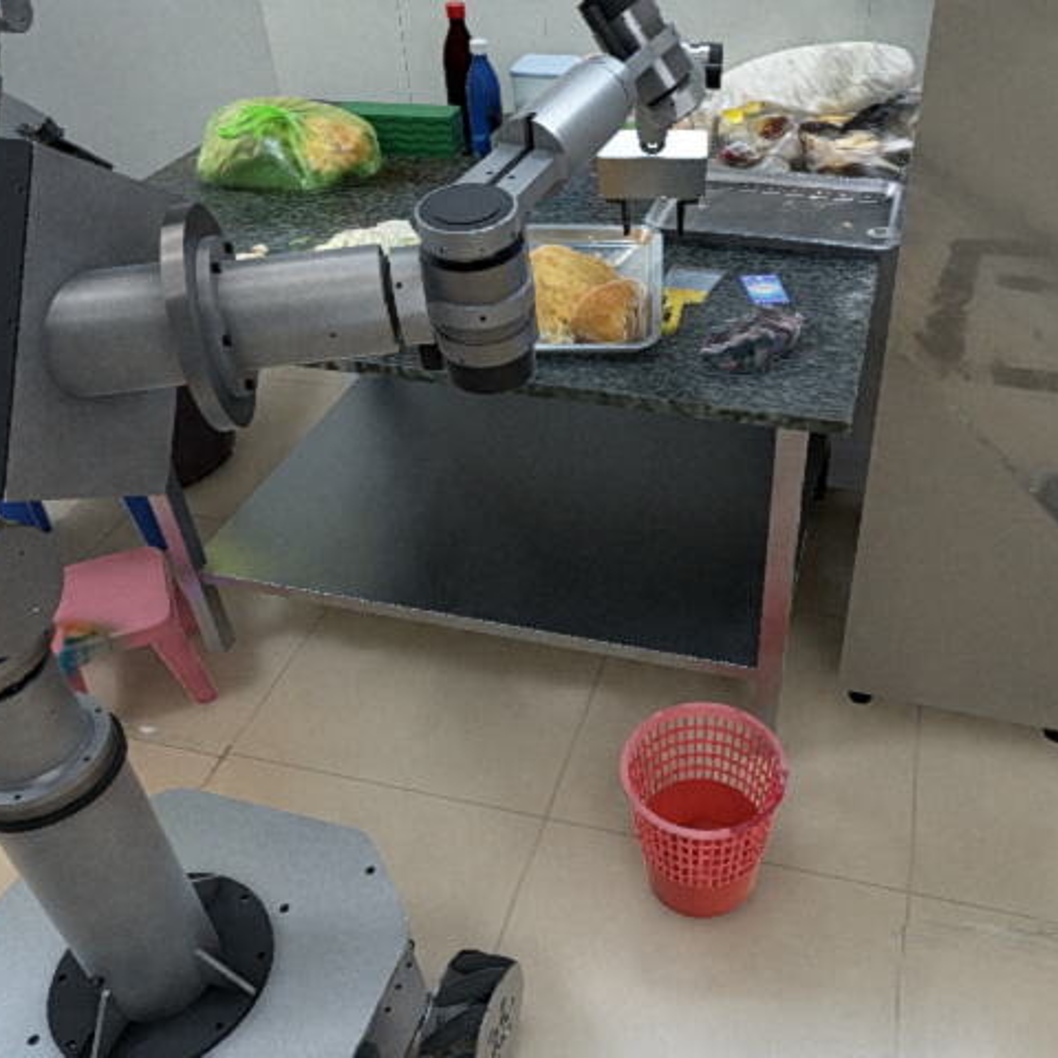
### Determine the physical width of the red plastic basket.
0.2 meters

### Can you estimate how long the green plastic bag at (267, 135) is?
My estimate is 0.3 meters.

### How long is the red plastic basket, measured along its longest visible side?
It's 0.3 meters long.

